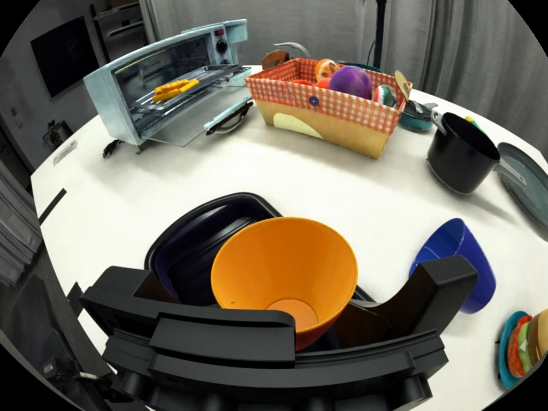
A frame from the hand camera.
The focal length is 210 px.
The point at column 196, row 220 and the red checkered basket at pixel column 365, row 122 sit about 24.9 cm from each other.
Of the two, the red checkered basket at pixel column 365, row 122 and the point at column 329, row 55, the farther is the point at column 329, row 55.
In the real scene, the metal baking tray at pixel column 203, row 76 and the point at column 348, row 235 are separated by 42.5 cm, point to point.
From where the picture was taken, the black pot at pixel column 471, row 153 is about 19.0 cm away.
